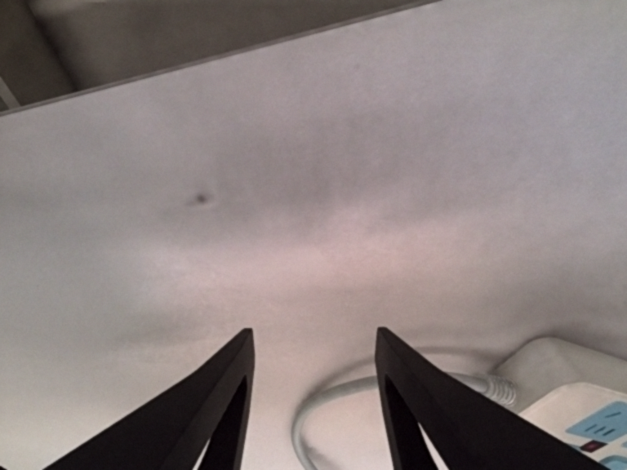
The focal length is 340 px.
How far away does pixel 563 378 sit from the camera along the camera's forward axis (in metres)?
0.163

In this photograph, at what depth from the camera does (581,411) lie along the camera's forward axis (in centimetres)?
17.2

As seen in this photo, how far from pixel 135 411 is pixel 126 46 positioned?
190 mm

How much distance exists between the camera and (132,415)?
60mm

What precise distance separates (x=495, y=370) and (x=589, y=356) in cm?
4.6

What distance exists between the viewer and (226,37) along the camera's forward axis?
0.178 m

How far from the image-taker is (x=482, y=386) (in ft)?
0.585

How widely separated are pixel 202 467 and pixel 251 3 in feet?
0.635

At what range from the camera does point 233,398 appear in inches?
3.87

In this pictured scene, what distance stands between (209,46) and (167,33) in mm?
21

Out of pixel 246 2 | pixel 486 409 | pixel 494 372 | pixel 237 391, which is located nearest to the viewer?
pixel 486 409

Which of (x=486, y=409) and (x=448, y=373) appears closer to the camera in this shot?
(x=486, y=409)

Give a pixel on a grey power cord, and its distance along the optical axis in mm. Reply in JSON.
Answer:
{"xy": [369, 383], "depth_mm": 184}

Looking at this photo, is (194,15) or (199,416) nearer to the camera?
(199,416)

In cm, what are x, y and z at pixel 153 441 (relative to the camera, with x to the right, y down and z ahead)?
(-2.5, 3.2, 5.3)

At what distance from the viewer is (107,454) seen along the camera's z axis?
5.1cm

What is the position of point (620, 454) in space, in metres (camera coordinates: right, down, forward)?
(0.180, 0.128, 0.199)

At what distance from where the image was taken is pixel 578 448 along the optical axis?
194mm
